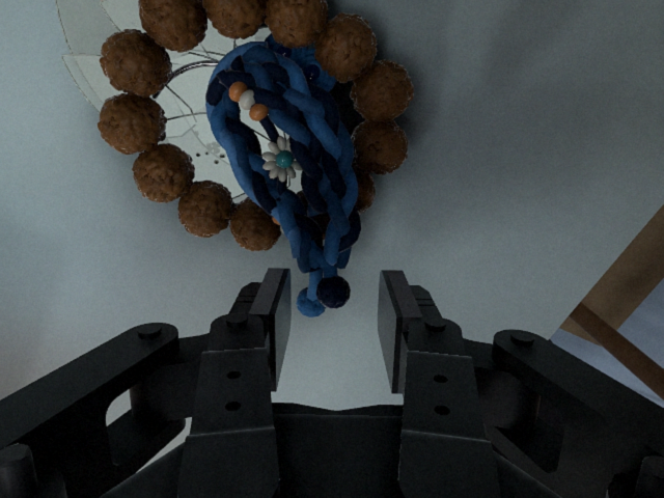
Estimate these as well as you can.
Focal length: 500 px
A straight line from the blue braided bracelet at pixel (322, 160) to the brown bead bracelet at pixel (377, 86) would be 1.1 inches long.
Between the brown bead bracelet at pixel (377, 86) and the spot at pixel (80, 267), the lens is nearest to the brown bead bracelet at pixel (377, 86).
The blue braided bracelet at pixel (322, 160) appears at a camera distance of 6.1 inches.
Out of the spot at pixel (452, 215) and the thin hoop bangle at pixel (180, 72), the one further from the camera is the spot at pixel (452, 215).
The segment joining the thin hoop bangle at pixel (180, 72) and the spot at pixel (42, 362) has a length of 5.6 inches.
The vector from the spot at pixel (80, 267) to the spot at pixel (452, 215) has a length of 5.8 inches.
